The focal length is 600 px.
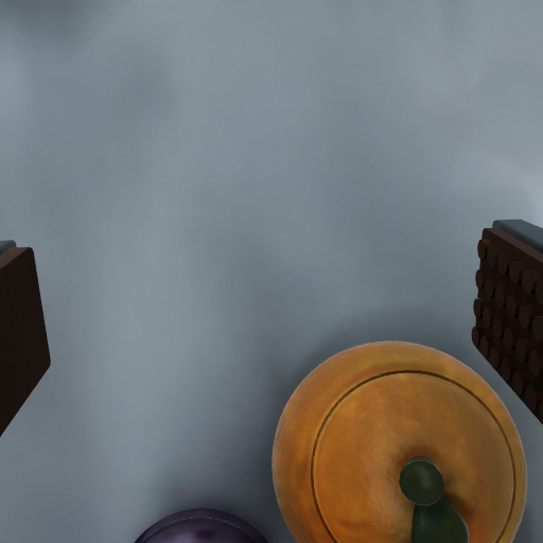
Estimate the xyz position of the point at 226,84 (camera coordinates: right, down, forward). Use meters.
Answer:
(-0.023, -0.097, 0.313)

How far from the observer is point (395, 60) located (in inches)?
12.48

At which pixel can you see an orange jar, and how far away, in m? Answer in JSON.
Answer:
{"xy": [337, 384], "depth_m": 0.226}

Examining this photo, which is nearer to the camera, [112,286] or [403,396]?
[403,396]

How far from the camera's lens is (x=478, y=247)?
0.305 ft

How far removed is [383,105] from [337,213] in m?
0.06

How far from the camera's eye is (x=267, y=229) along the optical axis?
0.30 meters

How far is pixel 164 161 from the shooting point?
305 mm

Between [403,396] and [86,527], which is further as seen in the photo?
[86,527]

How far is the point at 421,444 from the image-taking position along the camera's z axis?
0.678ft

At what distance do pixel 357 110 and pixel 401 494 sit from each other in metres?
0.19

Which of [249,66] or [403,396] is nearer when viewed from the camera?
[403,396]

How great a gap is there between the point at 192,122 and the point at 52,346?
13.1 cm

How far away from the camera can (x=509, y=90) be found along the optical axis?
0.31 meters

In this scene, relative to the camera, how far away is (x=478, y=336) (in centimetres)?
9.5

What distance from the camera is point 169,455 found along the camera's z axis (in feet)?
0.91

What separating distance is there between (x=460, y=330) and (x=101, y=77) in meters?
0.22

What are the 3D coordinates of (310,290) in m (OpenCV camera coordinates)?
(0.019, 0.009, 0.292)
